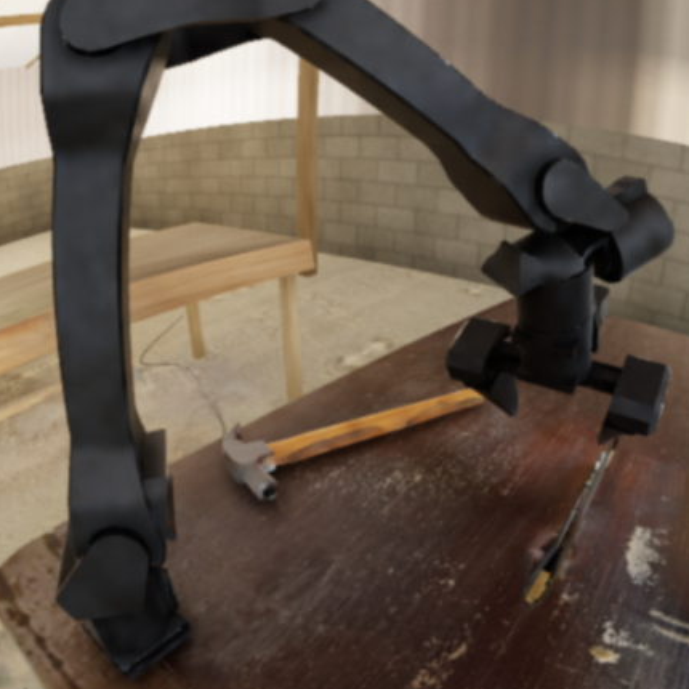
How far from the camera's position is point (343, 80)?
0.252 meters

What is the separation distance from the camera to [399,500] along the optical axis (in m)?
0.478

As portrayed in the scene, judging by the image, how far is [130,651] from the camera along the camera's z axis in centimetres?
28.0

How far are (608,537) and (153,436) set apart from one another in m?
0.404

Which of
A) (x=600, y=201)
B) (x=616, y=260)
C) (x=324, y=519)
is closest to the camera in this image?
(x=600, y=201)

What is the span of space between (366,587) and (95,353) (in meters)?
0.272

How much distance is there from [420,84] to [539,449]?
0.465 meters

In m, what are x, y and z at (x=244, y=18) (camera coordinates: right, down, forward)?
(-0.050, -0.145, 0.193)

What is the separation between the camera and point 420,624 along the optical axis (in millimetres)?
330

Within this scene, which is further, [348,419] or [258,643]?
[348,419]

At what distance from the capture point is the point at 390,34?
22.2 centimetres

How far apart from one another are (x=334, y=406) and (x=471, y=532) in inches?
11.60

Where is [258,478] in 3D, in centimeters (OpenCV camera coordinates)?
(-8.5, 12.7, 47.6)

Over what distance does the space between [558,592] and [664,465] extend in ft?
0.934

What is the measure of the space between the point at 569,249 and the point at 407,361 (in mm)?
553

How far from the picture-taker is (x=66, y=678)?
269 mm

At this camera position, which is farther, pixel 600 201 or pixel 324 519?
pixel 324 519

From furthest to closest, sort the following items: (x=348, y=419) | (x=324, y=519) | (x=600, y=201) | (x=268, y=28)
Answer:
(x=348, y=419)
(x=324, y=519)
(x=600, y=201)
(x=268, y=28)

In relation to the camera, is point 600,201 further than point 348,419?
No

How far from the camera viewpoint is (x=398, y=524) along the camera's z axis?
443mm

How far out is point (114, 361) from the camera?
0.772 ft

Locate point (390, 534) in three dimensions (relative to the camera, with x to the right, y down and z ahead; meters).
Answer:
(0.038, 0.170, 0.431)

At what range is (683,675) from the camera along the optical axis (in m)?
0.247
